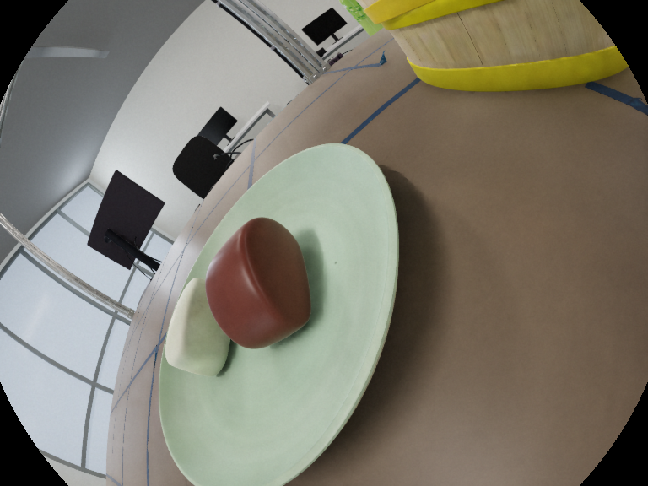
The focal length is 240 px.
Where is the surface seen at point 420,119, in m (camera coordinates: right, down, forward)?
(0.061, -0.078, 0.131)

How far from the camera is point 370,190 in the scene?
9.0 cm

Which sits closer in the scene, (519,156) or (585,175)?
(585,175)

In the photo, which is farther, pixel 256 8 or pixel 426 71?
pixel 256 8

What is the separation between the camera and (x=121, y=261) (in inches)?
32.30

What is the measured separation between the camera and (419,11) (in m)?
0.081

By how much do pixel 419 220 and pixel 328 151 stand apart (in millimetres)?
62

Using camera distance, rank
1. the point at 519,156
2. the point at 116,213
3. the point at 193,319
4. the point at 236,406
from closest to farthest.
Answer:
the point at 519,156, the point at 236,406, the point at 193,319, the point at 116,213

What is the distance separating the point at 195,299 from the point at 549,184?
0.181 metres

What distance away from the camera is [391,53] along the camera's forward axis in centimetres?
25.7

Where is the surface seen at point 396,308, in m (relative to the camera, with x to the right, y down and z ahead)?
(0.026, 0.023, 0.082)

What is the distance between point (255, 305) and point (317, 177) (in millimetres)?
88

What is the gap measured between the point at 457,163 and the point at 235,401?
159 mm

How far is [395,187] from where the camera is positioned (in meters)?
0.116

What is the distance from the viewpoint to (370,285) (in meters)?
0.079

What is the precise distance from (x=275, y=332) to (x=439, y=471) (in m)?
0.075

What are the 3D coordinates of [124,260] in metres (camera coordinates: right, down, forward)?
(-0.888, 0.077, 0.824)

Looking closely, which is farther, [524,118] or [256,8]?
[256,8]

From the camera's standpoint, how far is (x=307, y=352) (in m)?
0.091

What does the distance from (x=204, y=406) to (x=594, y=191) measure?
0.213 metres

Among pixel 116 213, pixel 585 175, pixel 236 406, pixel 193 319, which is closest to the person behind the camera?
pixel 585 175

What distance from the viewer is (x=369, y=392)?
7.0 centimetres

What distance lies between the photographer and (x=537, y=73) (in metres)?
0.067
